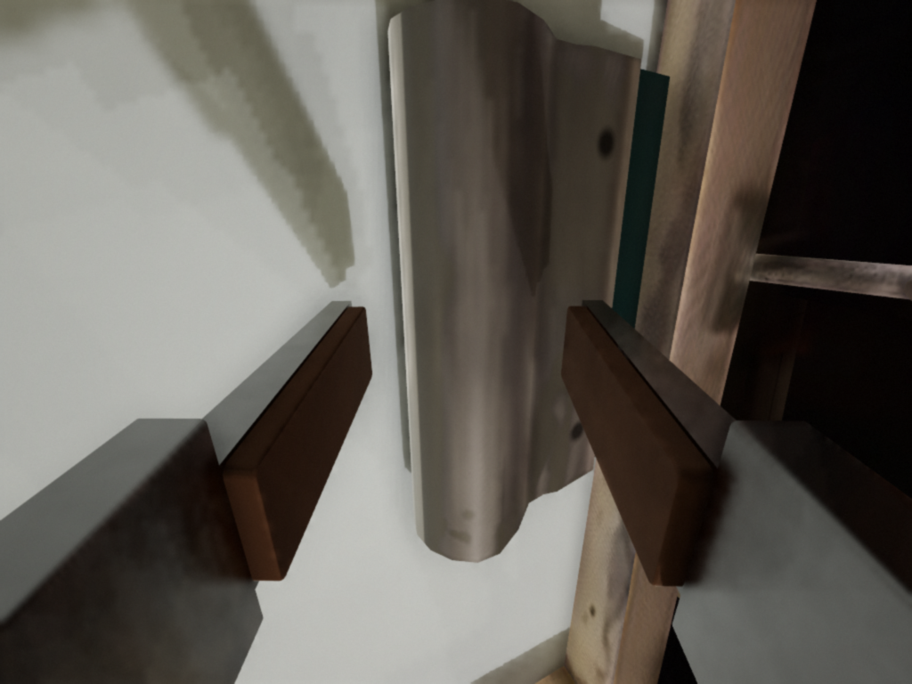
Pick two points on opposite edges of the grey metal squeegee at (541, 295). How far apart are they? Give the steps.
Real size: about 11.3 cm
Endpoints: (526, 8), (552, 492)
Size in the image = sqrt((552 - 526)^2 + (492 - 8)^2) = 485 px
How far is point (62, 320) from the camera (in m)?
0.077
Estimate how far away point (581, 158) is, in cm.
9.5
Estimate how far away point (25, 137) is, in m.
0.068
